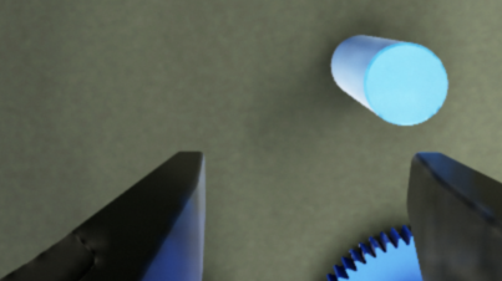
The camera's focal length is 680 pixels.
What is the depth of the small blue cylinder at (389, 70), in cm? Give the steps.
True size ~ 1.5 cm
Endpoints: (382, 117), (395, 41)
Size in pixels = sqrt((395 - 382)**2 + (117 - 41)**2) = 77 px
Depth = focal length * true size / size in pixels = 680 * 1.5 / 77 = 13.2 cm
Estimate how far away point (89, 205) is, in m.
0.19
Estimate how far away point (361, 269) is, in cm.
17.9
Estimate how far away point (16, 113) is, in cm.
18.6
